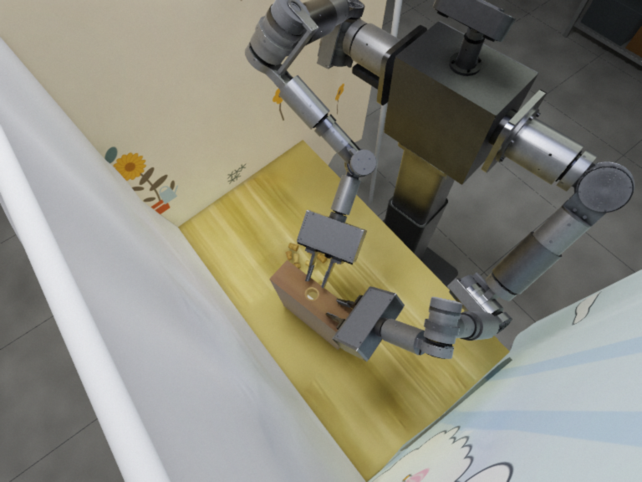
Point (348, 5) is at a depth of 1.005 m.
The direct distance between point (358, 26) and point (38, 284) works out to 2.104 m.
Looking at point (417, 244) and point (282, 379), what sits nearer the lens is point (282, 379).
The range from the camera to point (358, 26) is 1.055 m.
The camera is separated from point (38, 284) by 2.143 m.
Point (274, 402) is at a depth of 0.849 m.
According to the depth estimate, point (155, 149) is 1.071 m from the camera.
